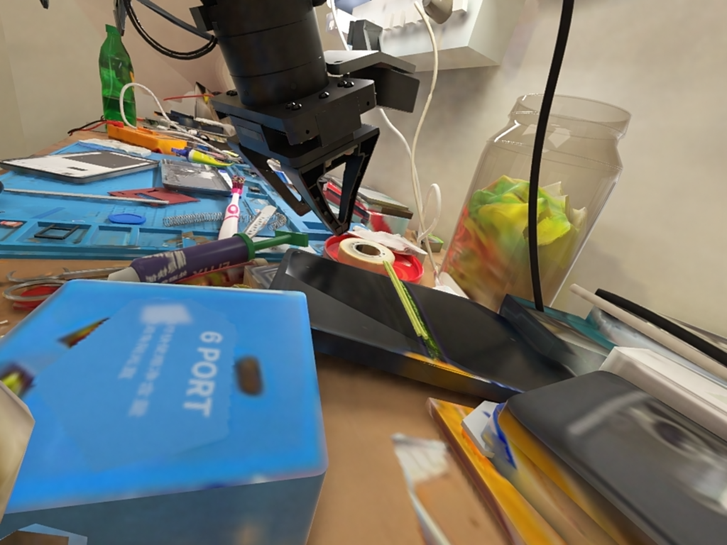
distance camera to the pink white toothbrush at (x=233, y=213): 30.2 cm
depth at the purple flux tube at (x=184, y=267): 18.9 cm
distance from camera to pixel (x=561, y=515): 10.4 cm
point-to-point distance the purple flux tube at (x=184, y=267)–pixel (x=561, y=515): 21.5 cm
